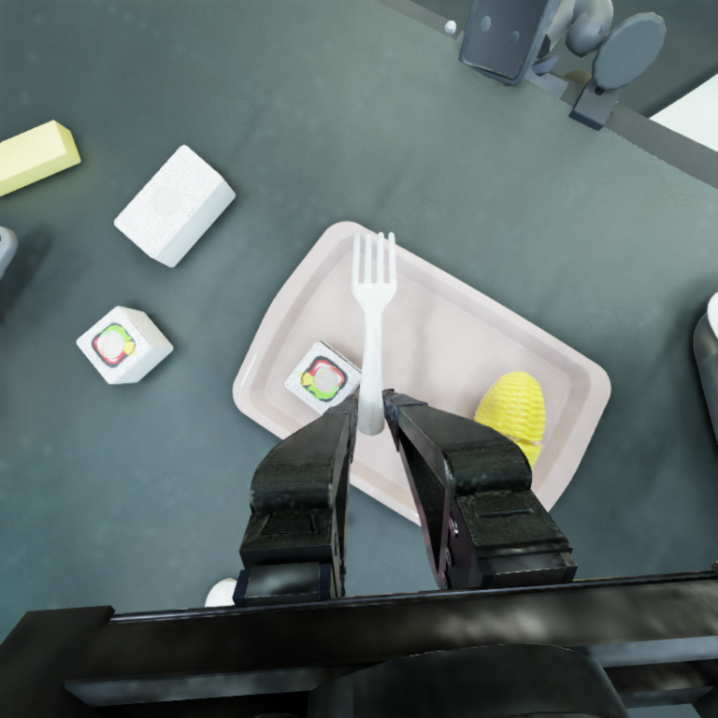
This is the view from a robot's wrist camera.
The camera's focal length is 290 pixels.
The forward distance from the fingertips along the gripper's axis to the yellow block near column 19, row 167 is 12.9 centimeters.
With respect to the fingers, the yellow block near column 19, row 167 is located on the left.
